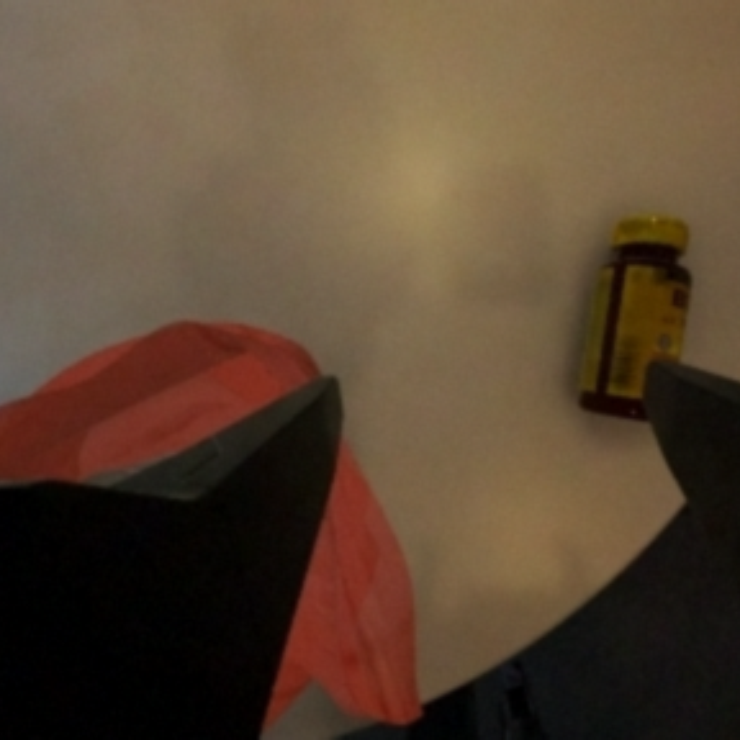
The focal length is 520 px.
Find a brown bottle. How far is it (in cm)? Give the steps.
Location: (625, 322)
Edge pixels: (622, 418), (649, 241)
Apparent size = sqrt((649 - 622)**2 + (418 - 241)**2) = 179 px
Actual size ~ 9.5 cm
Distance from the camera = focal length * actual size / apparent size = 520 * 9.5 / 179 = 27.6 cm
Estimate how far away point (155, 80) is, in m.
0.329
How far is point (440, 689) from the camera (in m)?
0.315
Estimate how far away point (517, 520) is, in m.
0.315
